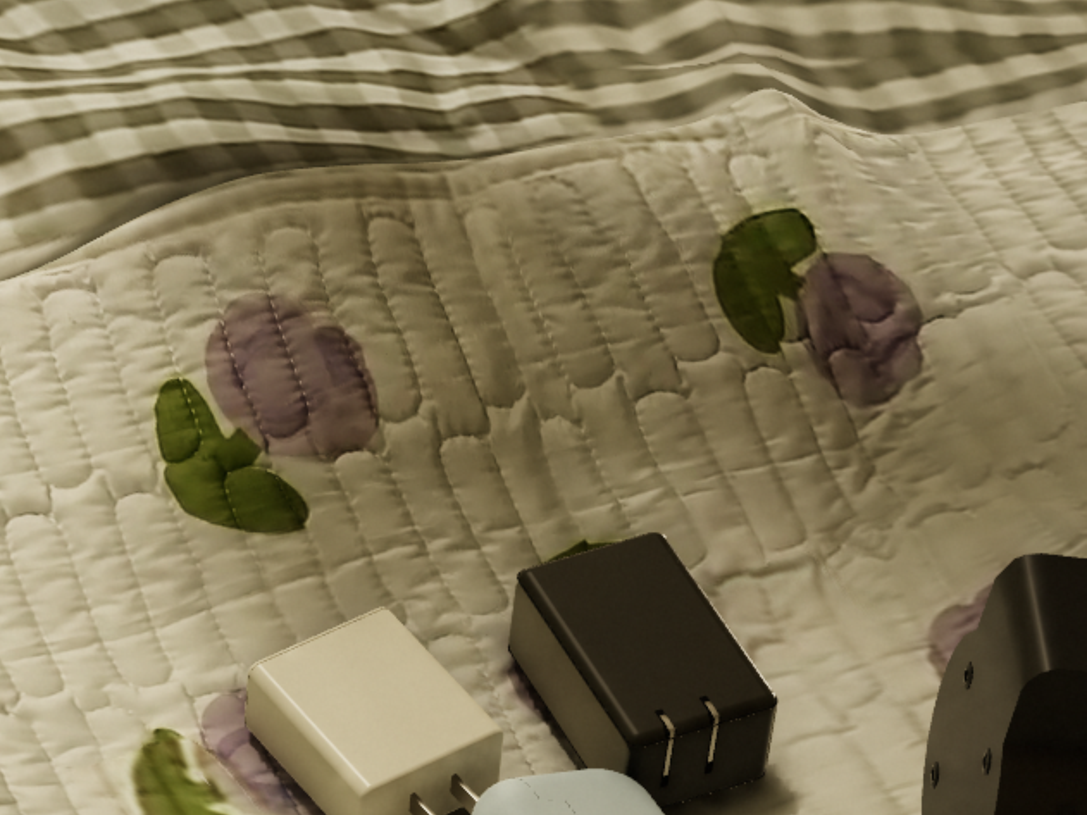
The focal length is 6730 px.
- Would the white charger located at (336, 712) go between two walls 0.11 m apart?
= Yes.
